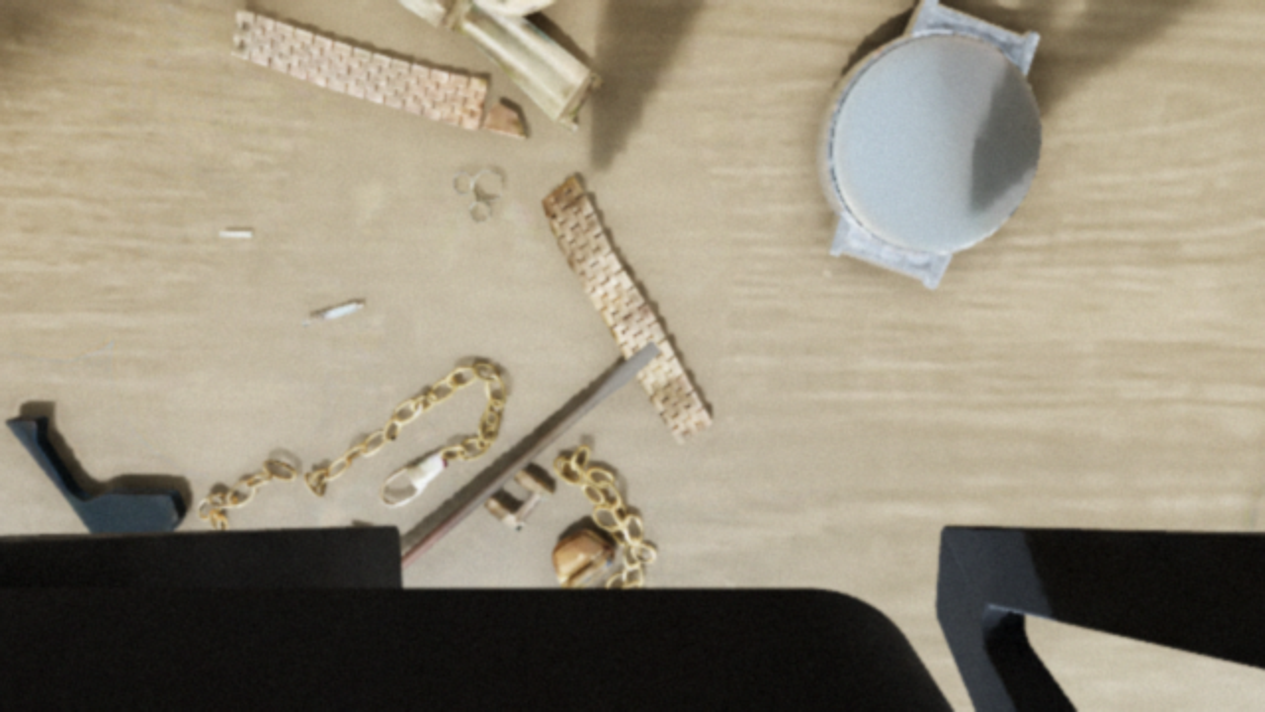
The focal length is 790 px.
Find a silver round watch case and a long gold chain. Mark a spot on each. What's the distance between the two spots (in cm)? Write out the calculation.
Silver round watch case: pixel (965, 141), depth ≈ 16.7 cm
Long gold chain: pixel (418, 471), depth ≈ 18.8 cm
Gap across the image ≈ 14.3 cm
Depth gap = 18.8 - 16.7 = 2.1 cm
Distance = √(gap across the image² + depth gap²) = √(14.3² + 2.1²) = 14.5 cm
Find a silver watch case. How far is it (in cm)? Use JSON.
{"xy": [927, 266], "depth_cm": 17.7}
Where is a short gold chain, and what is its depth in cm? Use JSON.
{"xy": [574, 465], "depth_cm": 18.8}
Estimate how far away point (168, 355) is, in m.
0.184
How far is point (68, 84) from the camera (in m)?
0.172
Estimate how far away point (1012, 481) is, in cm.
19.5
